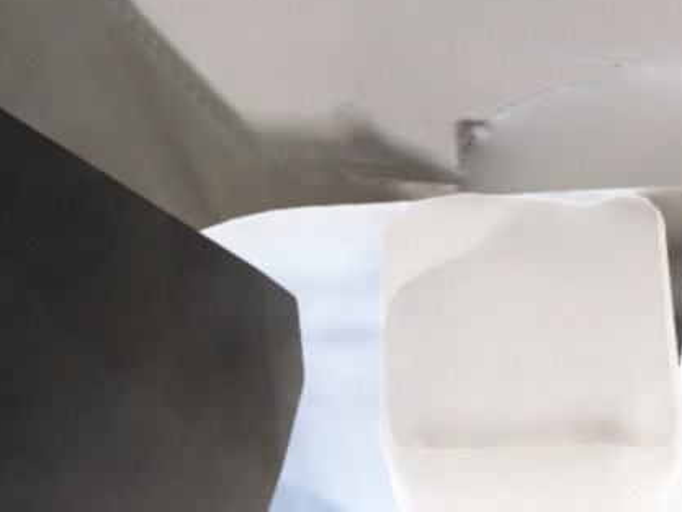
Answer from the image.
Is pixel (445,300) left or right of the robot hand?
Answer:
left
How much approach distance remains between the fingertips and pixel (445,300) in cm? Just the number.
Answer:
1.8
